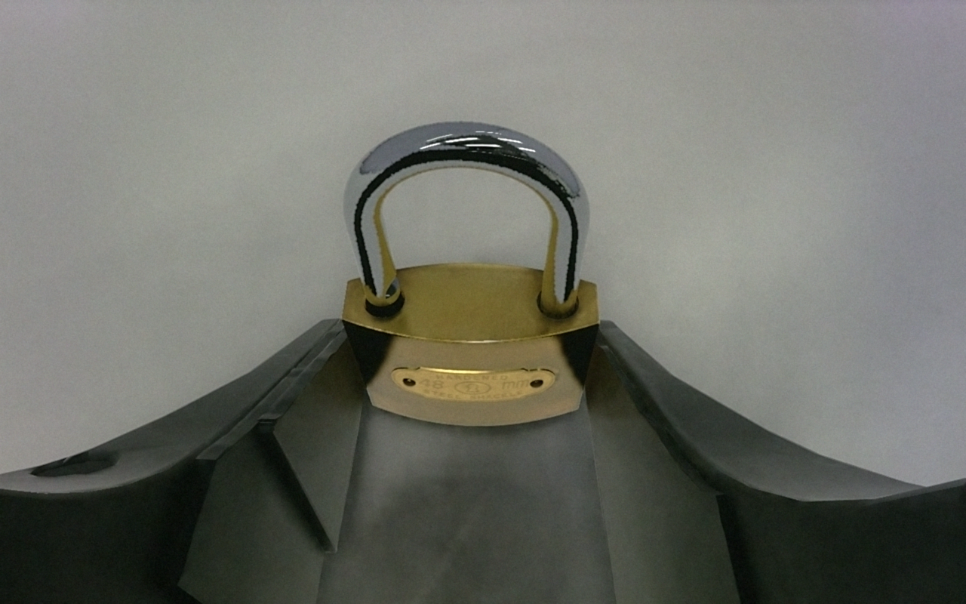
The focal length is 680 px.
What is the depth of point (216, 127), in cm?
19.0
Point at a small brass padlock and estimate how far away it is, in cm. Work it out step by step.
Location: (480, 325)
Edges: (359, 273), (580, 273)
Apparent size = 580 - 359 = 221 px
Actual size ~ 3.8 cm
Distance = focal length * actual size / apparent size = 680 * 3.8 / 221 = 11.7 cm
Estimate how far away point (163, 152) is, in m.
0.185
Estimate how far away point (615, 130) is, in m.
0.209
